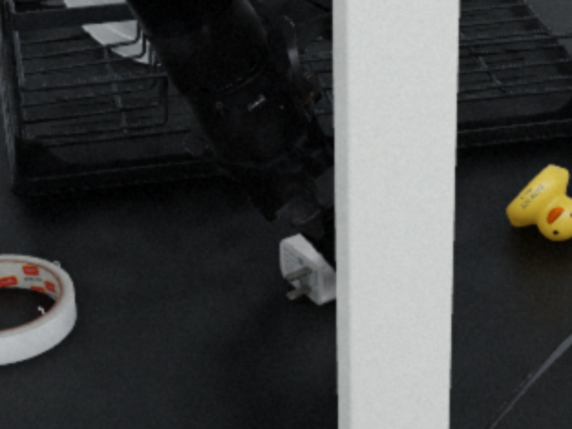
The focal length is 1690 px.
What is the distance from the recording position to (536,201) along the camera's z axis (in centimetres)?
103.0

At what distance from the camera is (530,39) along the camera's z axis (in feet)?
3.708

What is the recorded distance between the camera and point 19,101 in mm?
1115

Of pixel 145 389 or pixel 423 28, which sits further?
pixel 145 389

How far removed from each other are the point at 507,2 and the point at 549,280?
40.6 cm

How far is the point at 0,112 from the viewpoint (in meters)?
1.222

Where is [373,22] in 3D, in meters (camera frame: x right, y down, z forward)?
(0.029, -0.063, 0.552)

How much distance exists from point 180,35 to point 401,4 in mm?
317

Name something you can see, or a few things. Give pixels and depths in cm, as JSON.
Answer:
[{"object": "yellow rubber duck", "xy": [536, 207], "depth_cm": 103.1}]

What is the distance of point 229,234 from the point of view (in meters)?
1.064

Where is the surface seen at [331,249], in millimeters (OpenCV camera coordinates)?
(25, 19, 932)

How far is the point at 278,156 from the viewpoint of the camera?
0.909m

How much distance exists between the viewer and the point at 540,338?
95.2 cm

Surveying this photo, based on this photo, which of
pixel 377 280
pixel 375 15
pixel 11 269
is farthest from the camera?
pixel 11 269

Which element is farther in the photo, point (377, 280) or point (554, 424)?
point (554, 424)

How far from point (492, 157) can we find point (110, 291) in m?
0.293

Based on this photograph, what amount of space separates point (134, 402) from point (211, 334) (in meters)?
0.075

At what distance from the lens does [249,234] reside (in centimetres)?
106.4
